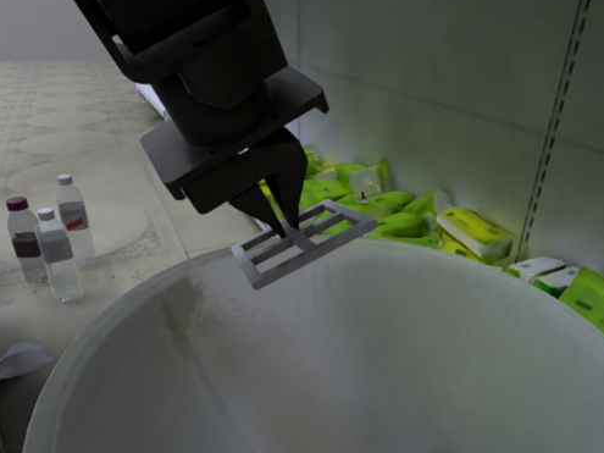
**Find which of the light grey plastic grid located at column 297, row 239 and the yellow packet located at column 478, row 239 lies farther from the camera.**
yellow packet

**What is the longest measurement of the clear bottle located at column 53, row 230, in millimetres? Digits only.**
173

